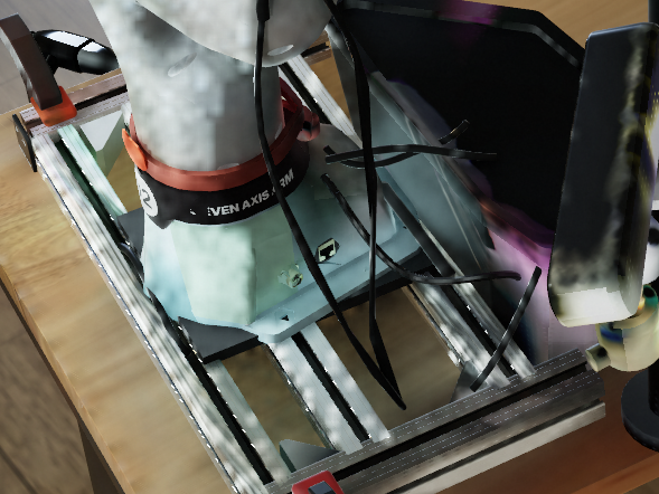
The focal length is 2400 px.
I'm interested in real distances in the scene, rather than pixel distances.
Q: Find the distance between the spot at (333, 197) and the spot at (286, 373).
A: ~14 centimetres
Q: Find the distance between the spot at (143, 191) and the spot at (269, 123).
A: ~12 centimetres
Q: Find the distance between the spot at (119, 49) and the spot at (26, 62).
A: ~33 centimetres
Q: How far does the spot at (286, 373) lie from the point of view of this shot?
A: ~185 centimetres
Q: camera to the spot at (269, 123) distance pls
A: ~174 centimetres
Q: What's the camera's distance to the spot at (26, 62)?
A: ~202 centimetres
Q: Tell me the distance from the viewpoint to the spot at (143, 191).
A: ~179 centimetres
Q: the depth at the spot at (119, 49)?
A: ~170 centimetres
